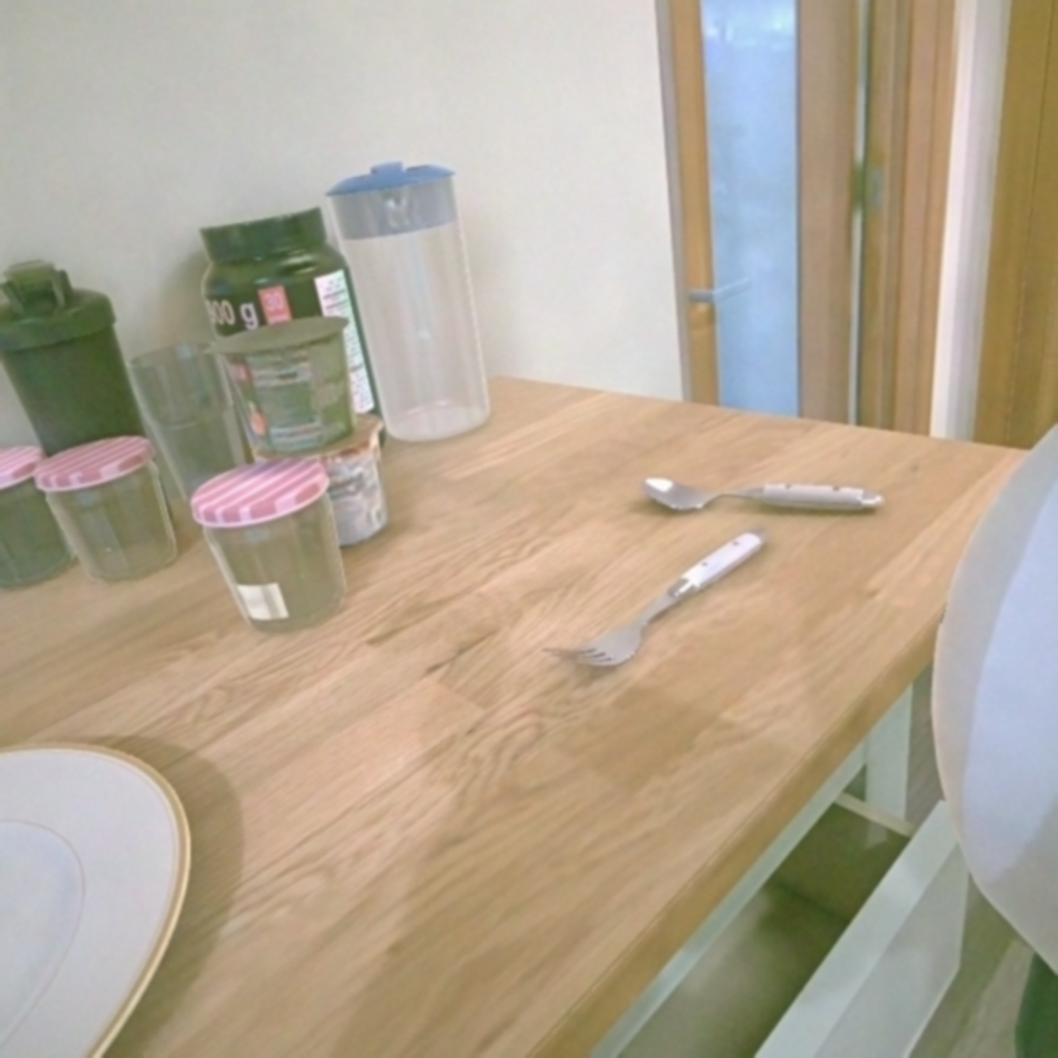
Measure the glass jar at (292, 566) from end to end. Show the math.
Actual size ≈ 7.2 cm
Opposite edges: (228, 585), (340, 553)
Apparent size = √((340 - 228)² + (585 - 553)²) = 116 px
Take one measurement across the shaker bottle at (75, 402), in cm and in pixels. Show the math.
Actual size ≈ 8.2 cm
Opposite edges: (60, 340), (85, 444)
Apparent size = √((85 - 60)² + (444 - 340)²) = 107 px
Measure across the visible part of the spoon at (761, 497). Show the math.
Actual size ≈ 16.3 cm
Opposite edges: (646, 493), (882, 502)
Apparent size = √((882 - 646)² + (502 - 493)²) = 236 px
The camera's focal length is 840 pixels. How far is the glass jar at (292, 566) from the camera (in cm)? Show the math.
Distance from the camera = focal length × actual size / apparent size = 840 × 7.2 / 116 = 52.1 cm
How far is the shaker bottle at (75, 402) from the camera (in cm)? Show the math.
Distance from the camera = focal length × actual size / apparent size = 840 × 8.2 / 107 = 64.4 cm
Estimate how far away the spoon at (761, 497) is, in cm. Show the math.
Distance from the camera = focal length × actual size / apparent size = 840 × 16.3 / 236 = 58.0 cm
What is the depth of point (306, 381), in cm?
57.8
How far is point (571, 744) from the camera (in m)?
0.406
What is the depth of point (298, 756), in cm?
42.8
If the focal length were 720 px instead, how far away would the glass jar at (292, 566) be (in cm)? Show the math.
Distance from the camera = focal length × actual size / apparent size = 720 × 7.2 / 116 = 44.7 cm
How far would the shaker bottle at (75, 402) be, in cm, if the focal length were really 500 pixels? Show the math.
Distance from the camera = focal length × actual size / apparent size = 500 × 8.2 / 107 = 38.3 cm
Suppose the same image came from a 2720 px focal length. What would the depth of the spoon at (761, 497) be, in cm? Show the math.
Distance from the camera = focal length × actual size / apparent size = 2720 × 16.3 / 236 = 187.9 cm
